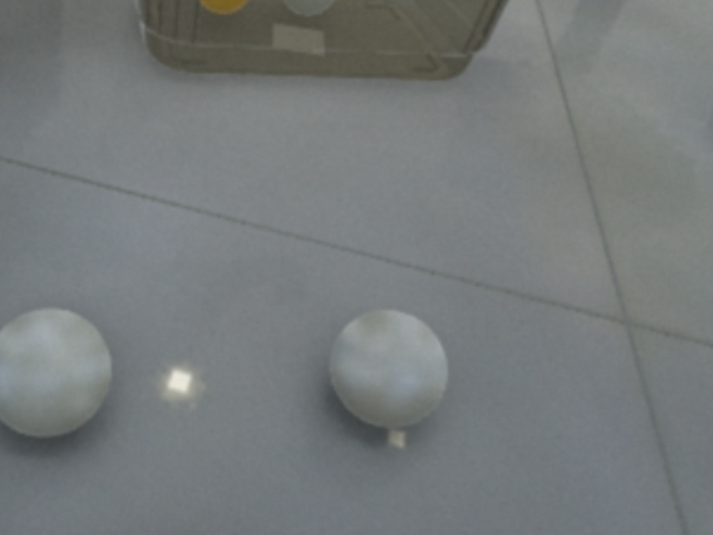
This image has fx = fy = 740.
<question>Distance of the white ball at (377, 382) from the lens? (Unit: centimeters) Digits only.</question>
<answer>25.3</answer>
<question>what is distance of pixel (10, 410) to the camera
(Unit: centimeters) Digits only.</question>
<answer>21.3</answer>
<question>which one closer to camera, pixel (425, 330) or pixel (34, 351)?</question>
<answer>pixel (34, 351)</answer>
<question>How much further from the camera does pixel (422, 349) appear to be than pixel (55, 372)? (Unit: centimeters) Digits only.</question>
<answer>4.5</answer>
<question>What's the depth to pixel (105, 382)? (Unit: centimeters) Digits only.</question>
<answer>22.9</answer>
<question>How far into the scene is pixel (46, 318), counting from the camera? (Unit: centimeters) Digits only.</question>
<answer>22.1</answer>
<question>How distant is the white ball at (377, 382) from pixel (422, 349)? (Unit: centimeters) Digits only.</question>
<answer>1.9</answer>
